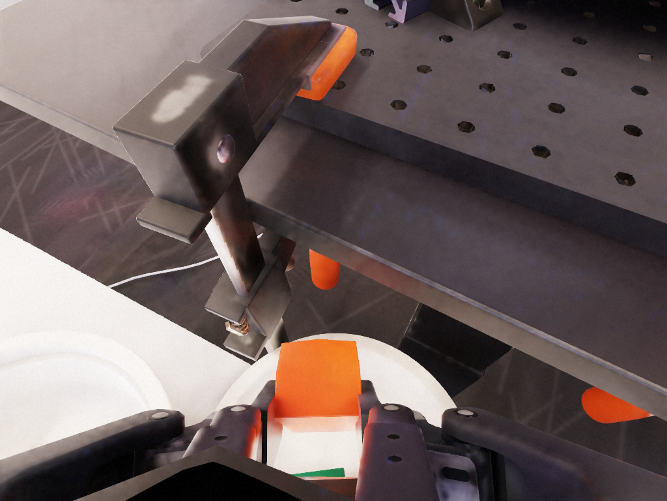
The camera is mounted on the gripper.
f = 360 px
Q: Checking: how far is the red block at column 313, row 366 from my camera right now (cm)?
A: Approximately 12.5cm.
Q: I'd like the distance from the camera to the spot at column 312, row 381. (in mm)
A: It's about 122mm away.
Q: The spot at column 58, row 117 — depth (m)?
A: I'd say 0.157m.
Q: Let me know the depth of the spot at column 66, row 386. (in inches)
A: Estimated at 8.2in.
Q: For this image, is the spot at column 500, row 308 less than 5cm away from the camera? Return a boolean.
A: False
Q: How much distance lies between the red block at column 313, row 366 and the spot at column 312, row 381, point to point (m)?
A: It comes to 0.005m.
